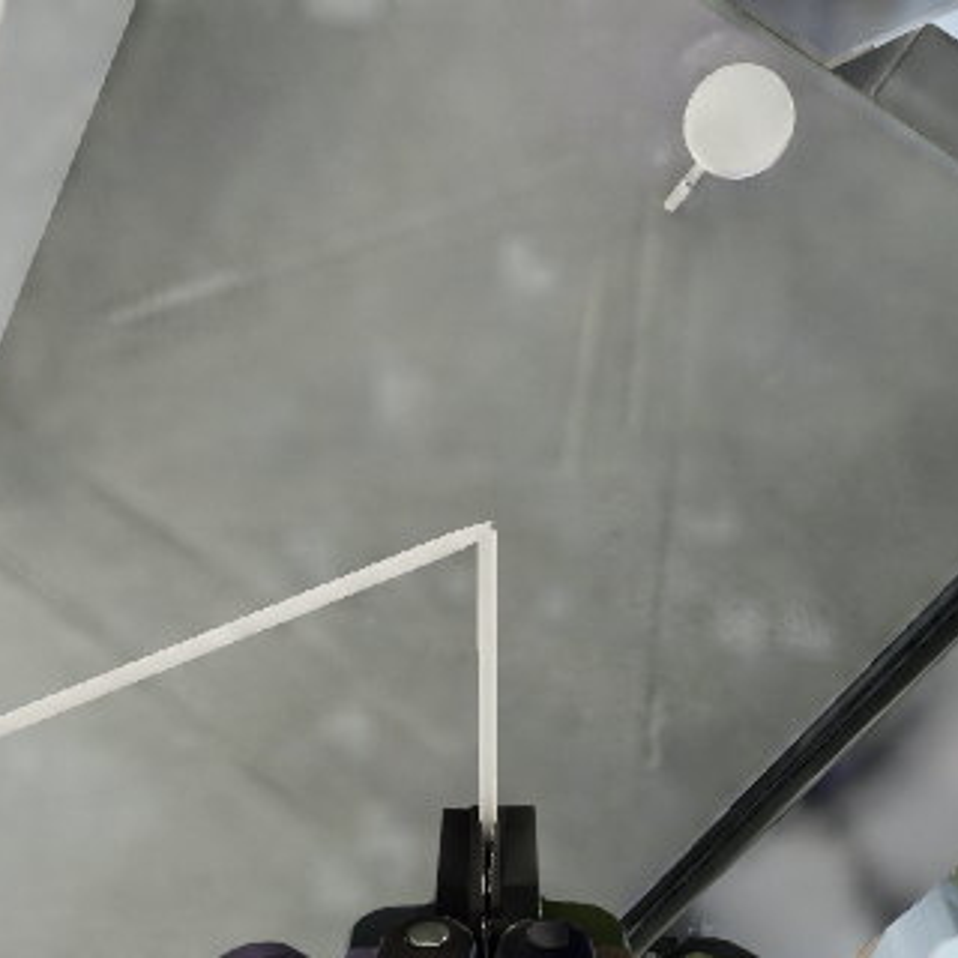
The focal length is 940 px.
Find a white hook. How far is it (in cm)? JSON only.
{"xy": [725, 121], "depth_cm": 28.0}
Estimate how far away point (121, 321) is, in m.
0.354
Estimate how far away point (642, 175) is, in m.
0.300
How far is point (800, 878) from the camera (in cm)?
38.1
